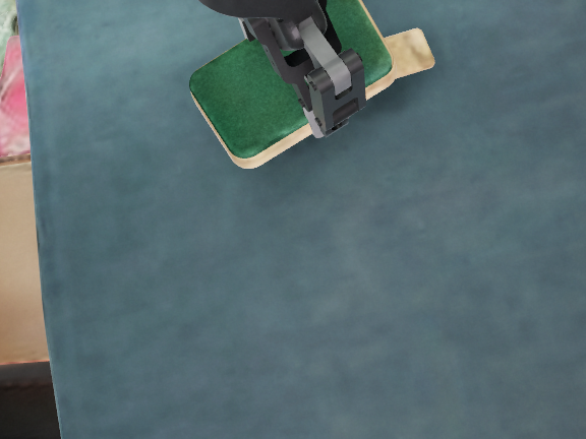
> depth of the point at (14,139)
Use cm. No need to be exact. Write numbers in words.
One hundred twenty-five centimetres.
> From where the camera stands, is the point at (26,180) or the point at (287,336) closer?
The point at (287,336).
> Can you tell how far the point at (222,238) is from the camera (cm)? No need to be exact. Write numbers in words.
Eighty-four centimetres.
